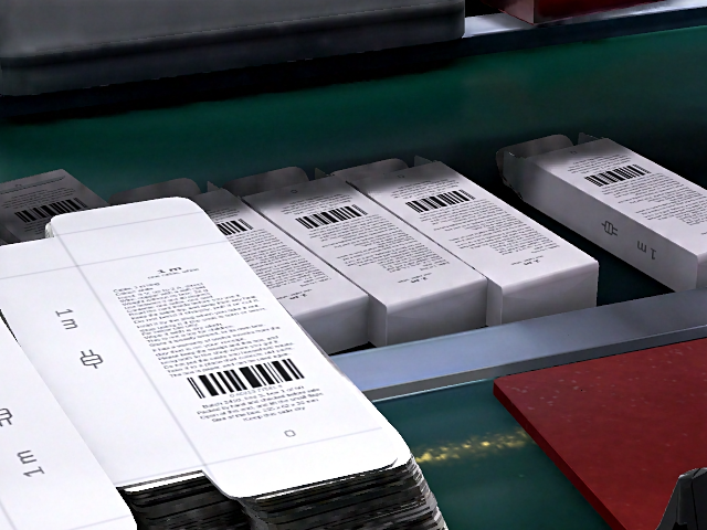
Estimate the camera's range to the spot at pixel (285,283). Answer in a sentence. Seen from the camera, the spot at pixel (285,283) lies at a depth of 99.0 cm.
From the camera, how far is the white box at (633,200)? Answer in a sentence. Relative to the camera, the white box at (633,200) sits at a depth of 108.7 cm.
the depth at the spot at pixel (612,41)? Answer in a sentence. The spot at pixel (612,41) is at a depth of 141.3 cm.
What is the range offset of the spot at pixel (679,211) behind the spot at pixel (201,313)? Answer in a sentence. Seen from the camera, the spot at pixel (679,211) lies further off than the spot at pixel (201,313) by about 36.5 cm.
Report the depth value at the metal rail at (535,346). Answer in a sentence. From the lens, the metal rail at (535,346) is about 97.1 cm away.
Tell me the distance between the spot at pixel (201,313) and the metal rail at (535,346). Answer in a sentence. Between the spot at pixel (201,313) and the metal rail at (535,346), the distance is 30.2 cm.
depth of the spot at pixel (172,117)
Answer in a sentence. The distance between the lens and the spot at pixel (172,117) is 127.2 cm.
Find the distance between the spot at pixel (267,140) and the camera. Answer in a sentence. The spot at pixel (267,140) lies at roughly 123.7 cm from the camera.
